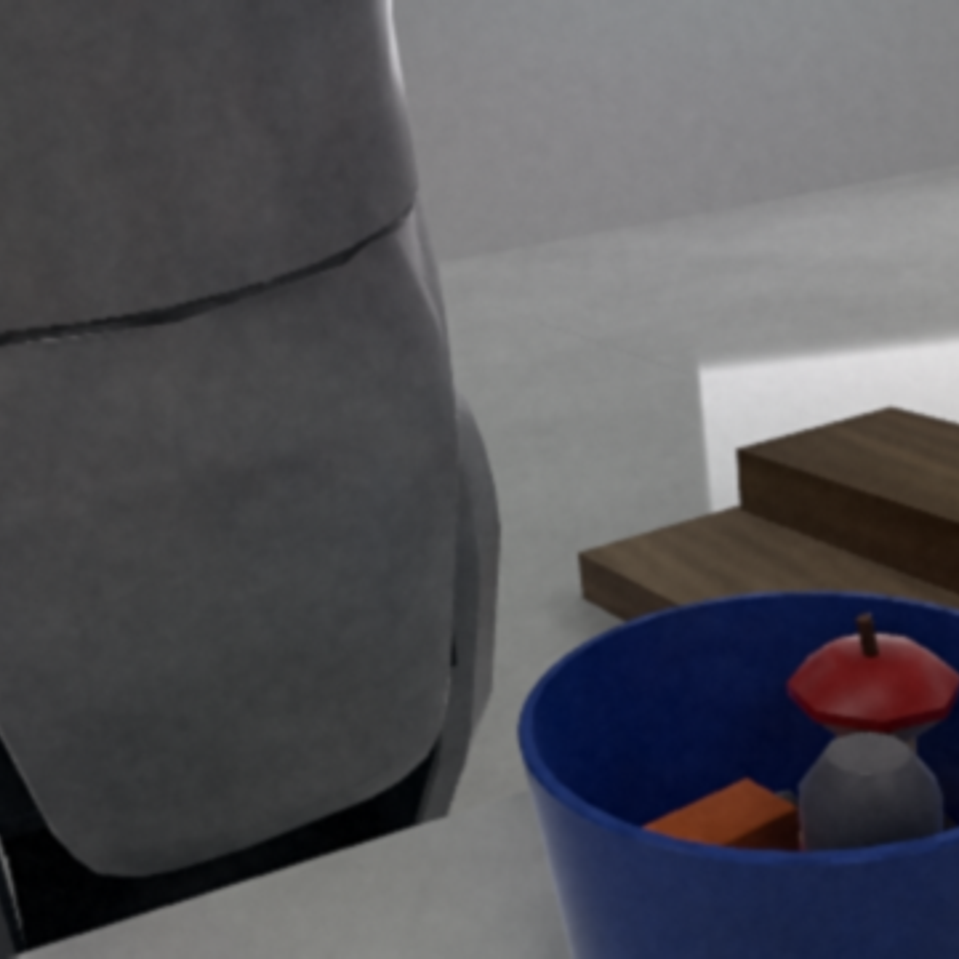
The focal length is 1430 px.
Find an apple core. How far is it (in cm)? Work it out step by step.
Pixel: (869, 675)
Endpoints: (820, 647), (929, 728)
Size in the image = √((929 − 820)² + (728 − 647)²) = 136 px
Actual size ≈ 3.2 cm
Depth = focal length × actual size / size in the image = 1430 × 3.2 / 136 = 33.6 cm
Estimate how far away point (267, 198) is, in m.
0.411
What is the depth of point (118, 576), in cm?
41.6
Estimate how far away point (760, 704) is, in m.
0.386
